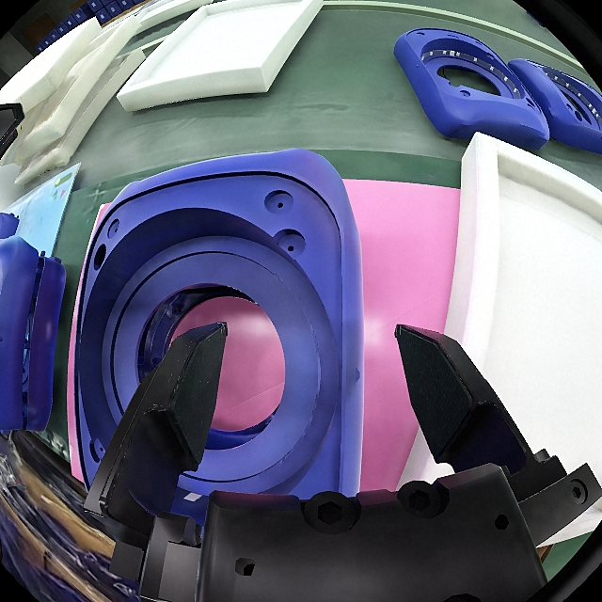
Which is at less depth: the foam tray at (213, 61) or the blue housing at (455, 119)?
The blue housing.
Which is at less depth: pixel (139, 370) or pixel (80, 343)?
Pixel (80, 343).
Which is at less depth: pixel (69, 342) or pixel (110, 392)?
Pixel (110, 392).
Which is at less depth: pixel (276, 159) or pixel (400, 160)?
Pixel (276, 159).
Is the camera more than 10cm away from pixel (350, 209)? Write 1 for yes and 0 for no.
1
